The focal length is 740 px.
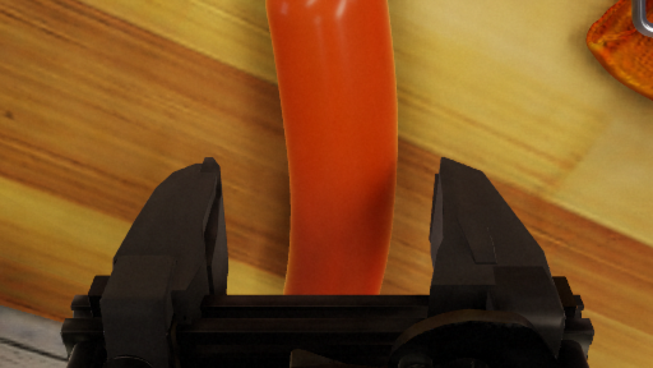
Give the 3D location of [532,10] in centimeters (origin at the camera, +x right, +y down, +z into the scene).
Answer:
(5.0, -4.2, 18.2)

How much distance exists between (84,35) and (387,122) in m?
0.079

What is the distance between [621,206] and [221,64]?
0.395 feet

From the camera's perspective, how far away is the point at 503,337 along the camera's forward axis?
125 mm

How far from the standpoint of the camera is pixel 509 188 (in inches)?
8.31

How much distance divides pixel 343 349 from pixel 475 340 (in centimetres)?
2.9

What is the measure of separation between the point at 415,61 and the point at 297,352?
90 millimetres

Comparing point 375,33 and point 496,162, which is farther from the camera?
point 496,162

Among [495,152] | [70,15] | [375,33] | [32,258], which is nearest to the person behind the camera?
[375,33]

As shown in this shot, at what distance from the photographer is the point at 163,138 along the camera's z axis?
0.202 metres

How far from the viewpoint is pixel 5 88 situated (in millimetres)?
194

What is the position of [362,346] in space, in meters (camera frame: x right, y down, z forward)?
(0.007, 0.031, 0.143)

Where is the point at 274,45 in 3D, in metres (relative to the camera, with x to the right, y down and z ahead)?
(-0.012, -0.031, 0.166)

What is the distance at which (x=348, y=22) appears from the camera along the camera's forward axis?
0.156m

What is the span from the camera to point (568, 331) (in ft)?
0.452

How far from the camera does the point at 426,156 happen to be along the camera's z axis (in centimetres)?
20.5

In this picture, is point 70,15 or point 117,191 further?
point 117,191

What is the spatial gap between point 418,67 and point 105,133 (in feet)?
0.281

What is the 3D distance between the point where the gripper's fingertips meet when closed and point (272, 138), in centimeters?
3.3

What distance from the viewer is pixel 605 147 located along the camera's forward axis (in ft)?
0.668

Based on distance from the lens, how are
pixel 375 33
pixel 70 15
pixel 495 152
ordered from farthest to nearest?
pixel 495 152 → pixel 70 15 → pixel 375 33

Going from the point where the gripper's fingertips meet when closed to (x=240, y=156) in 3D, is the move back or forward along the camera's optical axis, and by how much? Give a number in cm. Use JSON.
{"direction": "forward", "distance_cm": 2.6}

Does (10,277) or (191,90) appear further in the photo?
(10,277)

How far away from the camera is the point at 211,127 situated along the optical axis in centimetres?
20.0

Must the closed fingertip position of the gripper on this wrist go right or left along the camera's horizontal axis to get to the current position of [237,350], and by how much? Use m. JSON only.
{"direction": "left", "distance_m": 0.018}

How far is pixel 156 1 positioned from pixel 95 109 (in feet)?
0.116

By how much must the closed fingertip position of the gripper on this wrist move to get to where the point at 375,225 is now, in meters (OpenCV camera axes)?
(0.011, 0.005, 0.007)
